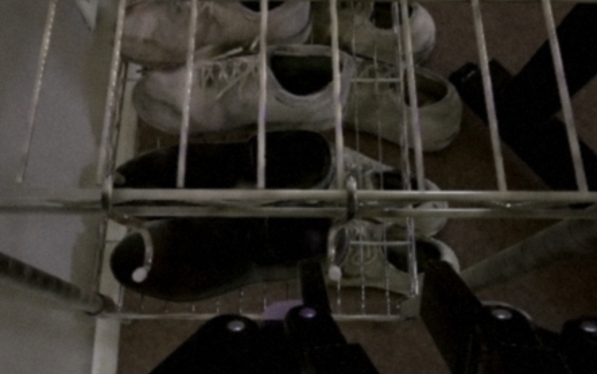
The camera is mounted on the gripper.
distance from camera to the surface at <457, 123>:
0.795 metres
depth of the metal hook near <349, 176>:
0.182 metres
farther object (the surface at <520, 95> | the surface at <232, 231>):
the surface at <520, 95>
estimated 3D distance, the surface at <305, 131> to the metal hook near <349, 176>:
0.408 metres
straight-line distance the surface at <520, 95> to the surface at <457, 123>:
0.097 metres
